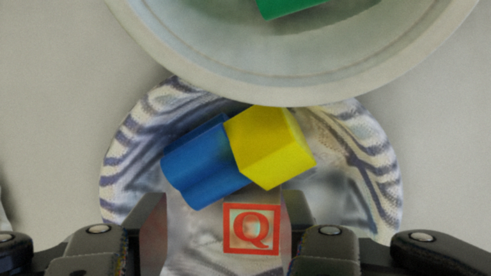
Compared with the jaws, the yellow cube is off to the right.
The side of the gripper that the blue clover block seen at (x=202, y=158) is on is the left.
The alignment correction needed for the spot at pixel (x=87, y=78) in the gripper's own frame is 7.8 centimetres left and 4.6 centimetres up.
